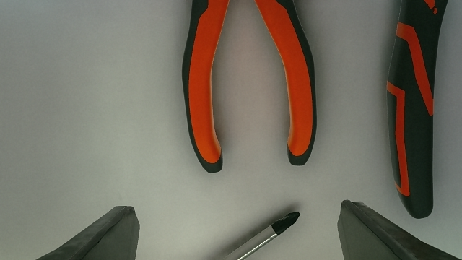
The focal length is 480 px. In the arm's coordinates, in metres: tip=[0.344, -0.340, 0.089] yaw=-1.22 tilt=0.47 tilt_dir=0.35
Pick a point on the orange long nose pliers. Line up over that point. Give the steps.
Orange long nose pliers: pixel (211, 14)
Where the gripper would land: (237, 116)
Offset right in the image ~ -0.009 m
Offset up in the image ~ 0.047 m
Image right, in the arm's axes = (cos(yaw), sin(yaw)) = (cos(-1.22), sin(-1.22)) = (0.344, -0.939)
Image up, in the arm's axes = (-sin(yaw), cos(yaw)) = (0.939, 0.344)
Move = offset right * image right + offset up * image up = -0.009 * (0.344, -0.939) + 0.047 * (0.939, 0.344) = (0.041, 0.025) m
Target = tip + move = (0.344, -0.340) + (0.041, 0.025) = (0.385, -0.315) m
Length of the move = sqrt(0.041**2 + 0.025**2) = 0.048 m
Lined up before the move (within 0.02 m)? 0.048 >= 0.02, so no
